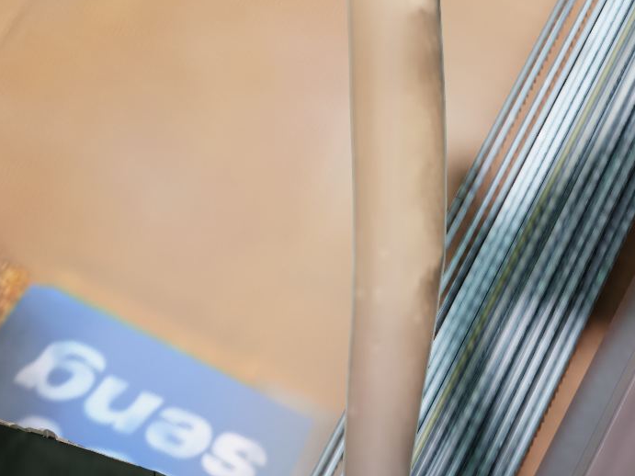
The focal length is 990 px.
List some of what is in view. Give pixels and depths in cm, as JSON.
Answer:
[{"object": "thin rod", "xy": [516, 275], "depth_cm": 26.8}]

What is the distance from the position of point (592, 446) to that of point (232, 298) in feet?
0.348

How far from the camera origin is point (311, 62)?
0.291 meters

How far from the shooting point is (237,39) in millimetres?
293

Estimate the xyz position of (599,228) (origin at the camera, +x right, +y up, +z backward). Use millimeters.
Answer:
(77, 3, -267)

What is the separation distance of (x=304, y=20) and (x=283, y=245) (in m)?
0.070

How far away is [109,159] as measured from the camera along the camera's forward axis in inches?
11.19

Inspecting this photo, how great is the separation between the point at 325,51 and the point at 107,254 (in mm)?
87

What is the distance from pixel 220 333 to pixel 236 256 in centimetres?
2.2

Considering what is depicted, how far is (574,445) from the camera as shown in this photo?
0.764 feet

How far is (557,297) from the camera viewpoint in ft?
0.867

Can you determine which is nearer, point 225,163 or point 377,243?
point 377,243

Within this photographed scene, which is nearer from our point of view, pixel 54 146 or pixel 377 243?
pixel 377 243

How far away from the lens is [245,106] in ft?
0.945

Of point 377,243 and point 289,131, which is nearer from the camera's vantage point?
point 377,243

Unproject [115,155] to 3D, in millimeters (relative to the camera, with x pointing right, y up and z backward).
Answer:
(-58, 24, -284)

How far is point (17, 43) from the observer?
29.3 centimetres

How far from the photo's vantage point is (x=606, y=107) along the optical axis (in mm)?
286
